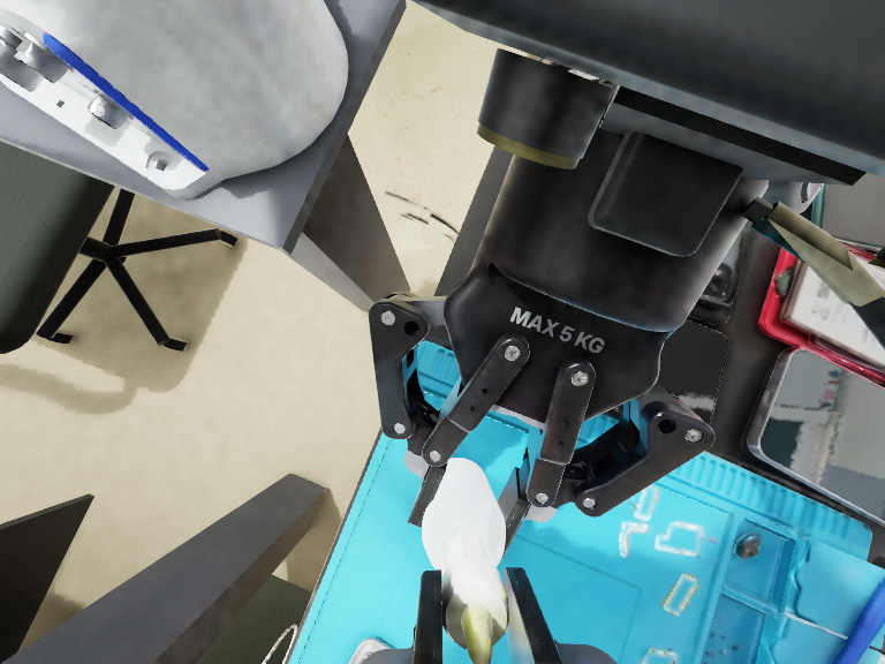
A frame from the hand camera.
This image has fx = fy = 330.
To aim at the smartphone located at x=789, y=427, where should the TCP go, across and up or down?
200 millimeters right, 38 millimeters up.
How far ahead along the tool axis is the smartphone located at x=789, y=427 from the TCP?
94 millimeters.
